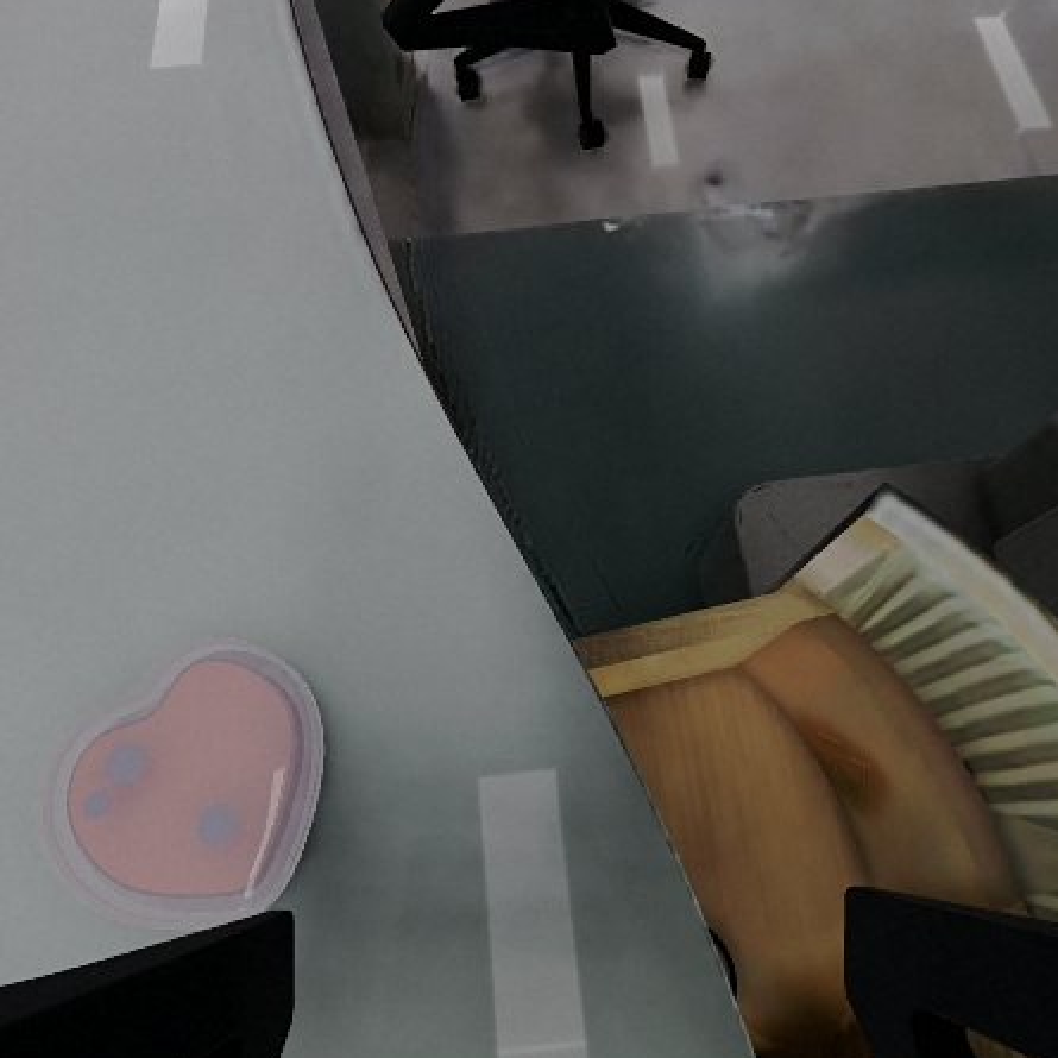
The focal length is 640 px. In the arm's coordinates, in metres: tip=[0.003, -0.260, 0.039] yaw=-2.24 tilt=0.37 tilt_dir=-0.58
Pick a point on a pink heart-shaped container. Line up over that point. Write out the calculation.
Pink heart-shaped container: at (181, 769)
Where the gripper would land: (564, 898)
Error right in the image ~ -0.073 m
Error up in the image ~ 0.024 m
Image right, in the arm's axes = (cos(yaw), sin(yaw)) = (cos(-2.24), sin(-2.24)) = (-0.620, -0.784)
Image up, in the arm's axes = (-sin(yaw), cos(yaw)) = (0.784, -0.620)
Move = error right * image right + error up * image up = -0.073 * (-0.620, -0.784) + 0.024 * (0.784, -0.620) = (0.064, 0.042) m
Goal = tip + move = (0.003, -0.260) + (0.064, 0.042) = (0.067, -0.218) m
Length of the move = sqrt(0.064**2 + 0.042**2) = 0.077 m
Already lined up (within 0.02 m)? 0.077 >= 0.02, so no
